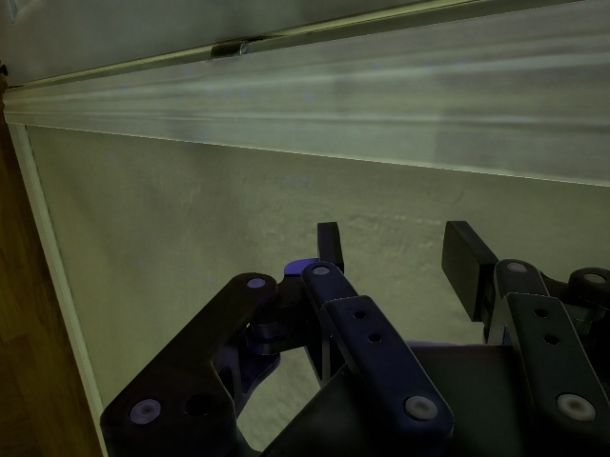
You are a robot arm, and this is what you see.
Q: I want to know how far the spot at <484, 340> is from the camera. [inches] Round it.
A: 5 in
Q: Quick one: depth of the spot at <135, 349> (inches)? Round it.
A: 29 in
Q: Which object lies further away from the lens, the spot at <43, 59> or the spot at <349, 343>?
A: The spot at <43, 59>
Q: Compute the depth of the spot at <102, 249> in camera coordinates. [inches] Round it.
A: 29 in
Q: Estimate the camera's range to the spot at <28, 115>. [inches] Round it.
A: 32 in
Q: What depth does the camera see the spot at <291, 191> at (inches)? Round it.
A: 12 in
